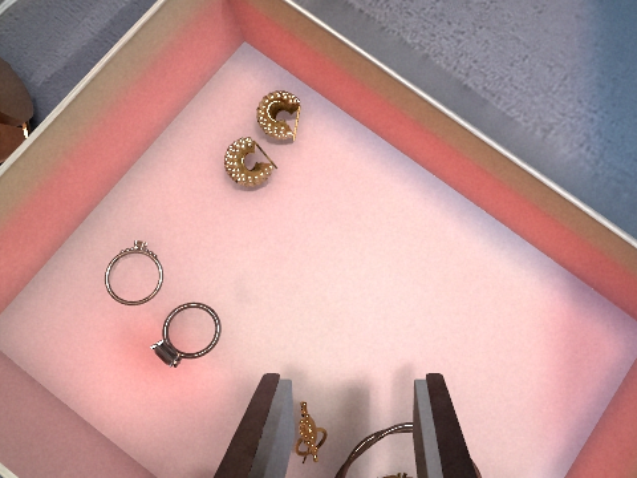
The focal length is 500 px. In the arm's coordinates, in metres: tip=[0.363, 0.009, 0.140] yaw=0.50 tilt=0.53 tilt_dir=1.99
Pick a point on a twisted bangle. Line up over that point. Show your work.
Twisted bangle: at (351, 460)
Going straight down, the gripper lands at: (352, 391)
Offset right in the picture ≈ 0.000 m
Offset up in the picture ≈ -0.023 m
Picture right, in the arm's axes = (cos(yaw), sin(yaw)) = (cos(0.50), sin(0.50)) = (0.878, 0.479)
Picture up, in the arm's axes = (-sin(yaw), cos(yaw)) = (-0.479, 0.878)
Move = offset right × picture right + offset up × picture up = 0.000 × (0.878, 0.479) + (-0.023) × (-0.479, 0.878) = (0.011, -0.020) m
New position = tip + move = (0.363, 0.009) + (0.011, -0.020) = (0.374, -0.011) m
Distance to move = √(0.011² + (-0.020)²) = 0.023 m
Lined up before moving (within 0.02 m)? 0.023 ≥ 0.02, so no
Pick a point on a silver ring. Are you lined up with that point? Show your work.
Silver ring: at (165, 352)
Going straight down, the gripper lands at: (352, 391)
Offset right in the picture ≈ -0.064 m
Offset up in the picture ≈ 0.013 m
Picture right, in the arm's axes = (cos(yaw), sin(yaw)) = (cos(0.50), sin(0.50)) = (0.878, 0.479)
Picture up, in the arm's axes = (-sin(yaw), cos(yaw)) = (-0.479, 0.878)
Move = offset right × picture right + offset up × picture up = -0.064 × (0.878, 0.479) + 0.013 × (-0.479, 0.878) = (-0.062, -0.019) m
New position = tip + move = (0.363, 0.009) + (-0.062, -0.019) = (0.301, -0.010) m
Distance to move = √((-0.062)² + (-0.019)²) = 0.065 m
Lined up (within 0.02 m)? 0.065 ≥ 0.02, so no
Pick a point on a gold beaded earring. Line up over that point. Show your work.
Gold beaded earring: at (232, 158)
Going straight down, the gripper lands at: (352, 391)
Offset right in the picture ≈ -0.044 m
Offset up in the picture ≈ 0.081 m
Picture right, in the arm's axes = (cos(yaw), sin(yaw)) = (cos(0.50), sin(0.50)) = (0.878, 0.479)
Picture up, in the arm's axes = (-sin(yaw), cos(yaw)) = (-0.479, 0.878)
Move = offset right × picture right + offset up × picture up = -0.044 × (0.878, 0.479) + 0.081 × (-0.479, 0.878) = (-0.077, 0.050) m
New position = tip + move = (0.363, 0.009) + (-0.077, 0.050) = (0.286, 0.059) m
Distance to move = √((-0.077)² + 0.050²) = 0.092 m
Lined up before moving (within 0.02 m)? 0.092 ≥ 0.02, so no
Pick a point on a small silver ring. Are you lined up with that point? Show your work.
Small silver ring: at (141, 248)
Going straight down, the gripper lands at: (352, 391)
Offset right in the picture ≈ -0.077 m
Offset up in the picture ≈ 0.050 m
Picture right, in the arm's axes = (cos(yaw), sin(yaw)) = (cos(0.50), sin(0.50)) = (0.878, 0.479)
Picture up, in the arm's axes = (-sin(yaw), cos(yaw)) = (-0.479, 0.878)
Move = offset right × picture right + offset up × picture up = -0.077 × (0.878, 0.479) + 0.050 × (-0.479, 0.878) = (-0.092, 0.007) m
New position = tip + move = (0.363, 0.009) + (-0.092, 0.007) = (0.271, 0.016) m
Distance to move = √((-0.092)² + 0.007²) = 0.092 m
Lined up (within 0.02 m)? 0.092 ≥ 0.02, so no
